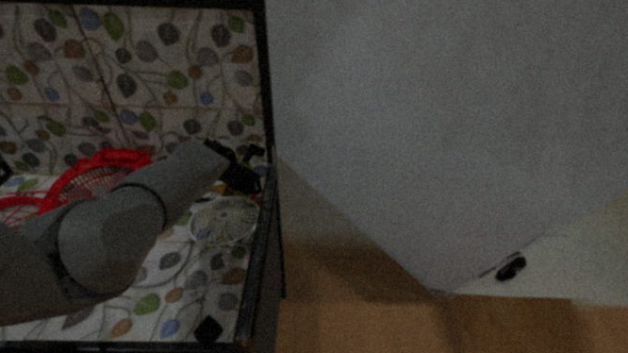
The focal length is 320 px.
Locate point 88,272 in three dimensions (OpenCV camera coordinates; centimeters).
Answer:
(-22.9, 9.6, 33.3)

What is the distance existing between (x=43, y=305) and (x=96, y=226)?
0.264 ft

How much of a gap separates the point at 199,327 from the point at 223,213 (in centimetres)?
30.2

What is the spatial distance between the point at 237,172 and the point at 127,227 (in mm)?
462

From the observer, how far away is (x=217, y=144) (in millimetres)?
764

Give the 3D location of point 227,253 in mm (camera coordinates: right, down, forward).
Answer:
(-213, 187, 796)

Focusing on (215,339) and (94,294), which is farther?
(215,339)

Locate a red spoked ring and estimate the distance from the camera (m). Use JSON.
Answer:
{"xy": [15, 199], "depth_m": 0.916}

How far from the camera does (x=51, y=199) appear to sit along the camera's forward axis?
2.724ft

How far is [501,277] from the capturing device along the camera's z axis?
1.55 meters

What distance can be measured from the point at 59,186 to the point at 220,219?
1.393 feet

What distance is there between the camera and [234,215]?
0.88 m

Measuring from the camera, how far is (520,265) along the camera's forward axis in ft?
5.29

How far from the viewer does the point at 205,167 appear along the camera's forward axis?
0.64 meters

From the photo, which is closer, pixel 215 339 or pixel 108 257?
pixel 108 257

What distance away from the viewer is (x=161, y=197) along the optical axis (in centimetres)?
48.0

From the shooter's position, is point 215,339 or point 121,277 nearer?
point 121,277

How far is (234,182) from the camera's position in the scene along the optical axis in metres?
0.85

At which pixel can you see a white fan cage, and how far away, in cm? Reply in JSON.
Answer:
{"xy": [223, 216], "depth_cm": 86.9}
